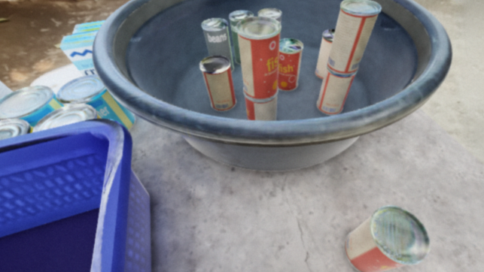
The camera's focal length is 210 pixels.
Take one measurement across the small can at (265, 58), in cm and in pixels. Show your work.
True size ≈ 4.7 cm
Edge pixels: (240, 58), (279, 58)
Size in pixels = 279 − 240 = 39 px
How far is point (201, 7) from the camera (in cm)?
46.9
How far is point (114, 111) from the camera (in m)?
0.34
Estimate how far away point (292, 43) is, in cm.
39.3
